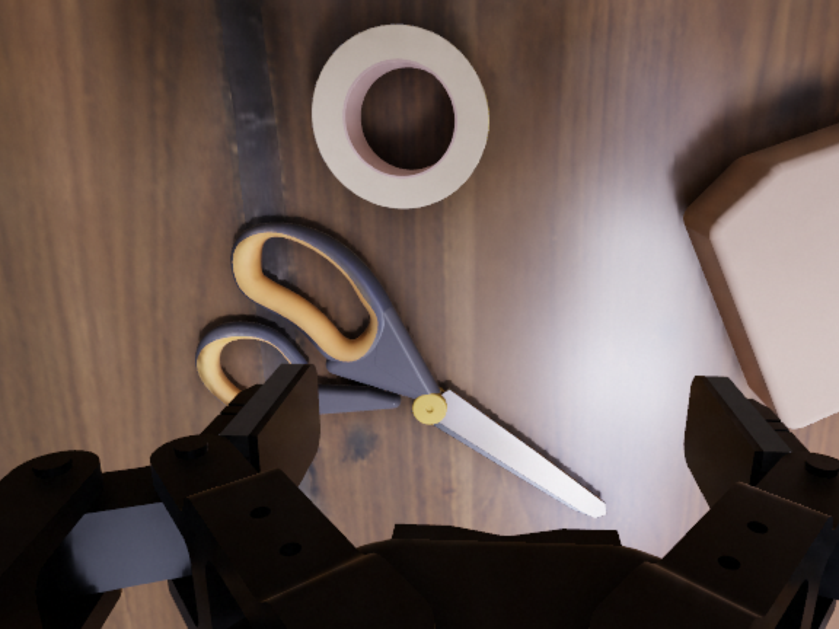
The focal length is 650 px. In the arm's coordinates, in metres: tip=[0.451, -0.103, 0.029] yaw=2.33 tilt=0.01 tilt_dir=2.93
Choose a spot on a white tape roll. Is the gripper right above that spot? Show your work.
White tape roll: at (334, 112)
Going straight down, the gripper lands at: (499, 273)
Offset right in the picture ≈ -0.061 m
Offset up in the picture ≈ 0.063 m
Picture right, in the arm's axes = (cos(yaw), sin(yaw)) = (cos(2.33), sin(2.33)) = (-0.688, 0.725)
Picture up, in the arm's axes = (-sin(yaw), cos(yaw)) = (-0.725, -0.688)
Move = offset right · picture right + offset up · picture up = -0.061 · (-0.688, 0.725) + 0.063 · (-0.725, -0.688) = (-0.004, -0.088) m
New position = tip + move = (0.451, -0.103) + (-0.004, -0.088) = (0.447, -0.191) m
Length of the move = √((-0.004)² + (-0.088)²) = 0.088 m
Lined up (within 0.02 m)? 0.088 ≥ 0.02, so no
